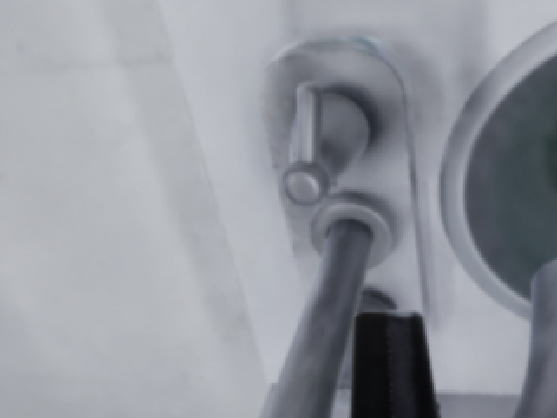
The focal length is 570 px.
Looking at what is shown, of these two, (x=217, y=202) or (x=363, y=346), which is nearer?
(x=363, y=346)

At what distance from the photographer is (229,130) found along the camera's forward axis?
25.5 centimetres

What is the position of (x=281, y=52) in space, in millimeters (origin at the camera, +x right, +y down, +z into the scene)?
(2, -60, 221)

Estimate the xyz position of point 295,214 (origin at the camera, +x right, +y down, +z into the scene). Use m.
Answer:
(0.008, 0.002, 0.252)

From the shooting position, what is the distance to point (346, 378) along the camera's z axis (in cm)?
23.0

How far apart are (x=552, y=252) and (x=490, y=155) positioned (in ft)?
0.214

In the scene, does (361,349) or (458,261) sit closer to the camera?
(361,349)

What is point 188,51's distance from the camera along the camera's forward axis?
0.788 ft

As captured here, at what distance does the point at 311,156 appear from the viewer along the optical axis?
0.587 ft

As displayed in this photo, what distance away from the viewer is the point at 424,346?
0.293 ft

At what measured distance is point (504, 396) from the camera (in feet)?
0.969

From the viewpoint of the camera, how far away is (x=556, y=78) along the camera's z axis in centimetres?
25.0

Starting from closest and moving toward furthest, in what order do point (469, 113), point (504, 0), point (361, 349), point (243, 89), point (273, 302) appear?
1. point (361, 349)
2. point (504, 0)
3. point (469, 113)
4. point (243, 89)
5. point (273, 302)

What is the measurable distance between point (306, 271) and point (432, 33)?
0.121m

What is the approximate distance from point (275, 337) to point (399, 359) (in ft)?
0.777

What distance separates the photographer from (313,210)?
248 millimetres

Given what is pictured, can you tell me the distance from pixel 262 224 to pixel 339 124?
92 millimetres
